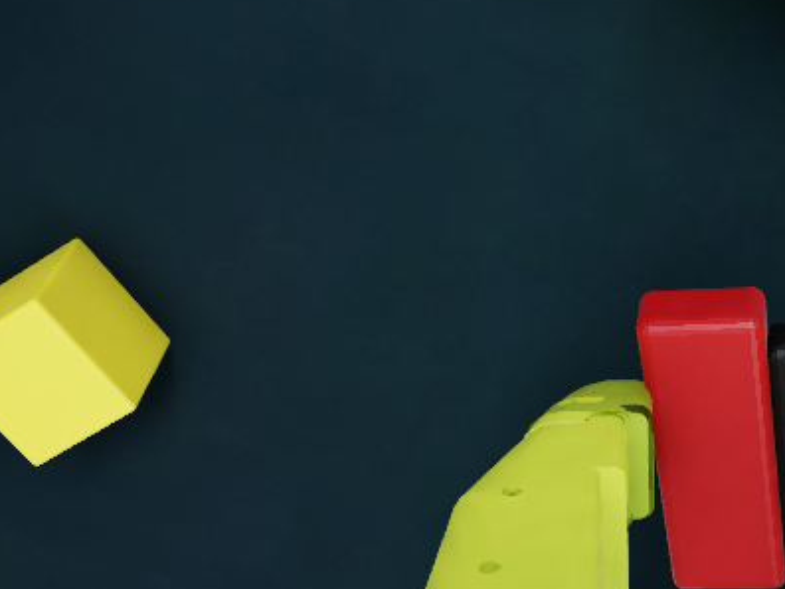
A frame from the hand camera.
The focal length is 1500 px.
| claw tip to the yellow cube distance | 93 millimetres. |
